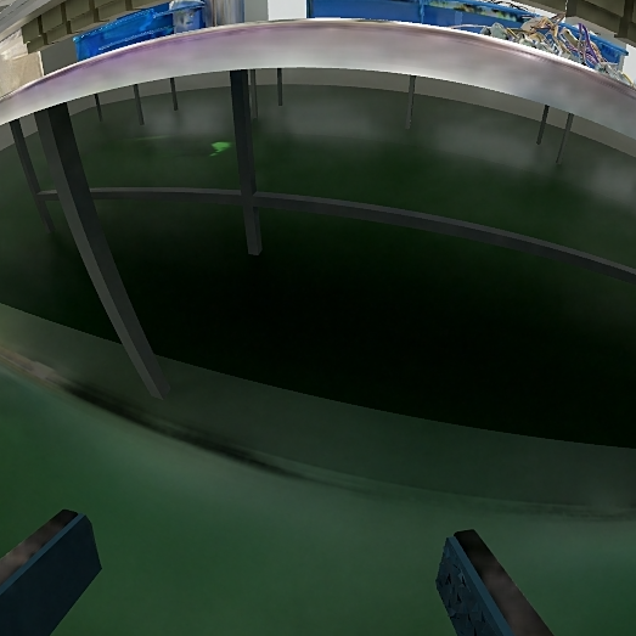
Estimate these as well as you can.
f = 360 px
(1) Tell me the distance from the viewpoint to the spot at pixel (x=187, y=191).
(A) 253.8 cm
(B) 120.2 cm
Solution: B
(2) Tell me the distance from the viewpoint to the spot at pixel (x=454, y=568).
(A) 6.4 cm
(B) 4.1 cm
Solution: A
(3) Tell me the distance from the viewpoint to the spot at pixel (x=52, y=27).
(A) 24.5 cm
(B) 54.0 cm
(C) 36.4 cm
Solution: A
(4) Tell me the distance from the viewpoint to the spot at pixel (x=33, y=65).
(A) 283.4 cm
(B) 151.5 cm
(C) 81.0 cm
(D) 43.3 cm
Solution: D
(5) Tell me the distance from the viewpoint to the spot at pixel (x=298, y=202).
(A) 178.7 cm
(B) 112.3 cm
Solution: B
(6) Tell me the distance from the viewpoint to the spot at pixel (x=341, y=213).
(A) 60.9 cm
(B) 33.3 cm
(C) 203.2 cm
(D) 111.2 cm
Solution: D
